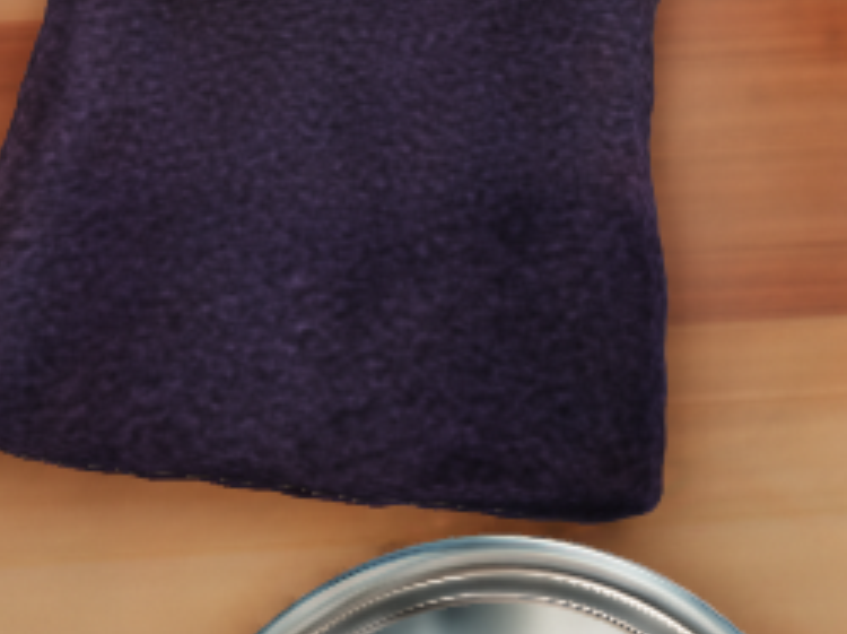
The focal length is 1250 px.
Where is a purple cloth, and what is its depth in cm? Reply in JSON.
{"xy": [394, 283], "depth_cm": 18.2}
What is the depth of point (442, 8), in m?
0.201
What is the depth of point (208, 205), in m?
0.188
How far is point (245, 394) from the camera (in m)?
0.174
